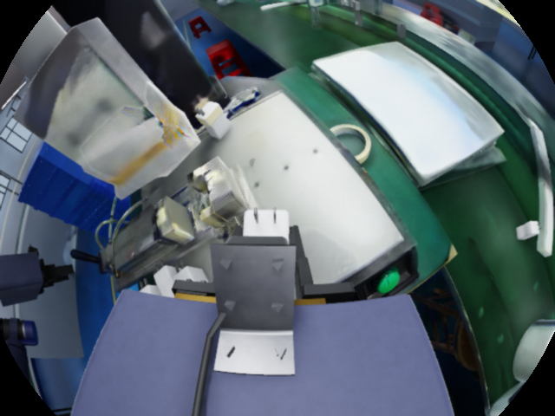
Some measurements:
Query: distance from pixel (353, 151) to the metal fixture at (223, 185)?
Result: 28.0 cm.
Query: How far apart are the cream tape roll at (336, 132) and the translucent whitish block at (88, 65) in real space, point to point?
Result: 43.1 cm.
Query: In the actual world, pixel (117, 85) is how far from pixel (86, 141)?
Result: 5.4 cm.
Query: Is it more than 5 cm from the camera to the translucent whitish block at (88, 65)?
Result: Yes.
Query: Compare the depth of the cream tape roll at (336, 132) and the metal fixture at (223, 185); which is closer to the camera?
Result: The metal fixture.
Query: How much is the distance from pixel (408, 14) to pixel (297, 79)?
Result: 119.7 cm.
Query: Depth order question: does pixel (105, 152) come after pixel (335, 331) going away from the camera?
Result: Yes.
